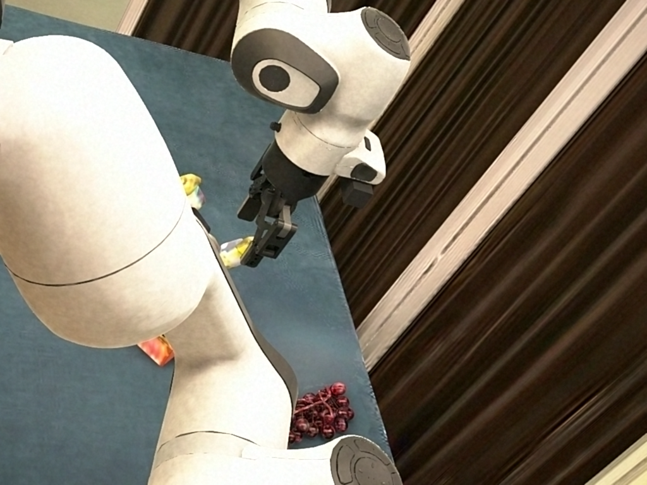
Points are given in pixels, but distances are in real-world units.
the point at (295, 14) distance from the point at (166, 461)	52 centimeters
the point at (251, 242) vs the point at (166, 461) depth delta	51 centimeters
camera range to the point at (131, 222)	58 centimeters
more remote of the point at (295, 14) and the point at (164, 156)	The point at (295, 14)
the point at (231, 244) camera depth	134 centimeters
3D dist the point at (251, 242) to the point at (275, 383)	47 centimeters
the point at (275, 383) z-depth	83 centimeters
the point at (164, 156)–the point at (231, 244) distance	74 centimeters
